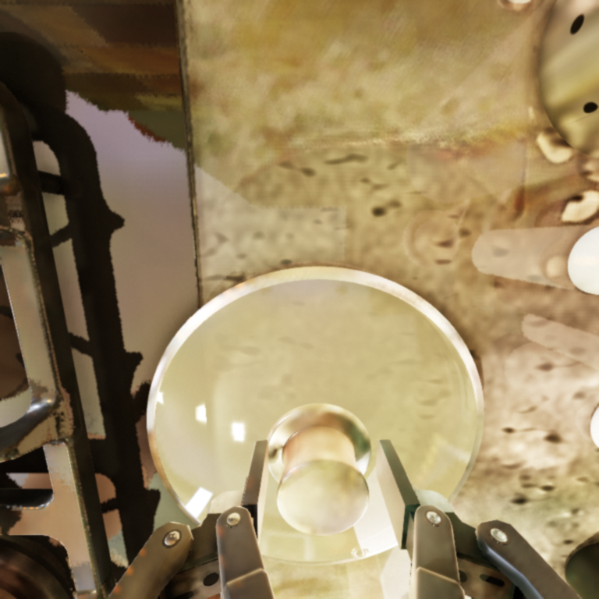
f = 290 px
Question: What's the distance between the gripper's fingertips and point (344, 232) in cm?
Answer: 11.5

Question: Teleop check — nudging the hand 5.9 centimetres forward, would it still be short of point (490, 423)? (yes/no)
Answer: No

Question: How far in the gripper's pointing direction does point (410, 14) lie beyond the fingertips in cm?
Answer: 3.2

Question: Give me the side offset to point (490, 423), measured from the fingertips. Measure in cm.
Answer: right by 10.8

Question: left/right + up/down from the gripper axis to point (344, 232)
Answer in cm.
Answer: right by 1.2 and up by 11.0

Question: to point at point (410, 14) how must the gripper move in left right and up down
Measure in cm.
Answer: right by 4.0 and up by 21.0

